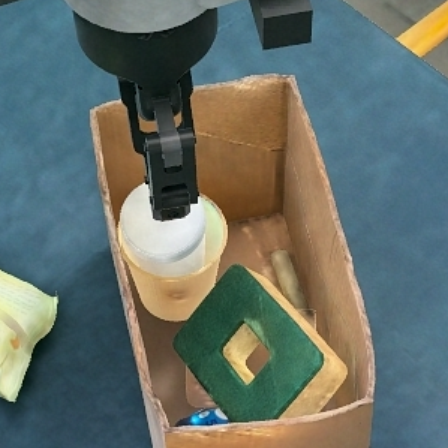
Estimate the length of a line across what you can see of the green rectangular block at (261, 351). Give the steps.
Physical size ≈ 7.6 cm
Edges: (211, 398), (301, 315)
Size in the image = √((301 - 211)² + (398 - 315)²) = 122 px
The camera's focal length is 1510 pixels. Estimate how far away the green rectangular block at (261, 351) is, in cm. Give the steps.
Depth = focal length · physical size / size in the image = 1510 · 7.6 / 122 = 94.1 cm
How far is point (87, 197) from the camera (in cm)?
111.3
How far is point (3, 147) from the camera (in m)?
1.14
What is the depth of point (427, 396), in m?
1.03
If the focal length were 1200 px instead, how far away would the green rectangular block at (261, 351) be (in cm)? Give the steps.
Depth = focal length · physical size / size in the image = 1200 · 7.6 / 122 = 74.8 cm
